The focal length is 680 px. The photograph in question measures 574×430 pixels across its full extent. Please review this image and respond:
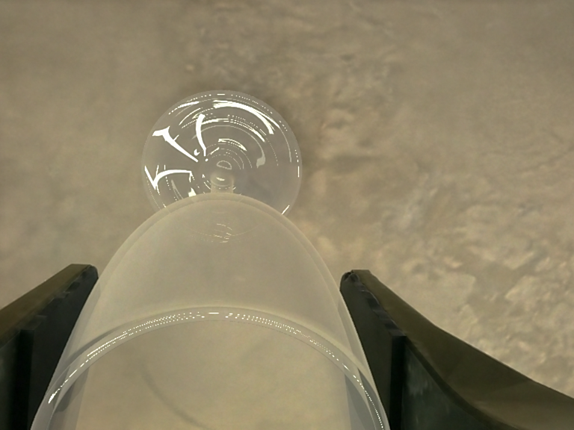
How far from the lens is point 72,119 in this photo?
0.989 feet

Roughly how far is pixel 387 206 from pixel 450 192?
0.100 ft

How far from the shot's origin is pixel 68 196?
1.023ft

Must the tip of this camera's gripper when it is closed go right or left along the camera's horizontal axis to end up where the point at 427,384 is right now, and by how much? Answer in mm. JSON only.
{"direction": "right", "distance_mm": 32}

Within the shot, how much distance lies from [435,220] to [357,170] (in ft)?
0.151

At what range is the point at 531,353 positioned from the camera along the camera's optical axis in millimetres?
352

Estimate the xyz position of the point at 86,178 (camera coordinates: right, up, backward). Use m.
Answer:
(-0.091, 0.016, -0.310)

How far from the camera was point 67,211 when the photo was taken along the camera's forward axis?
1.030 feet

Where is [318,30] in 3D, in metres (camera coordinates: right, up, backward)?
(0.014, 0.080, -0.297)

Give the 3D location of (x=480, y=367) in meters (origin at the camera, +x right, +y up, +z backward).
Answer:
(0.026, -0.020, -0.090)

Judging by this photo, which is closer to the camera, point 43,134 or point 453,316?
point 43,134

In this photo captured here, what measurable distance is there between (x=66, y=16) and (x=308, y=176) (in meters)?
0.126

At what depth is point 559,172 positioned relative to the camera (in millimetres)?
323

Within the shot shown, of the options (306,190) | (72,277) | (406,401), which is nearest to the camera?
(406,401)

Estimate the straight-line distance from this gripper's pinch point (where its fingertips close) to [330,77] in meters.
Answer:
0.180

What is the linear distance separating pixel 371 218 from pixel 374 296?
0.670ft

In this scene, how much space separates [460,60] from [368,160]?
6.0 centimetres

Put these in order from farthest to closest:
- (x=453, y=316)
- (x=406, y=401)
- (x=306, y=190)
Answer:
(x=453, y=316) > (x=306, y=190) > (x=406, y=401)

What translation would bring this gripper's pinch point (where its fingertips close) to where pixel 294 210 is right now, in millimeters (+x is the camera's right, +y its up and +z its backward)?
(17, 11, -181)

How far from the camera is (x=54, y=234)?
0.317 meters

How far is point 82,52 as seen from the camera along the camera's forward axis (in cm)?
29.3

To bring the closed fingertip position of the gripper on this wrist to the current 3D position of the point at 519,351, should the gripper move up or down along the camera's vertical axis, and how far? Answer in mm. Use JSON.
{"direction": "down", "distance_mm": 62}

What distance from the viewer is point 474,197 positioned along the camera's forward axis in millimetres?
324

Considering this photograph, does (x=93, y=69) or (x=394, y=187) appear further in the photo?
(x=394, y=187)

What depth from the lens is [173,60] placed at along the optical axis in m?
0.296

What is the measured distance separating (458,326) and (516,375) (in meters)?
0.266

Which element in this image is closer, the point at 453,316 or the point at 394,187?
the point at 394,187
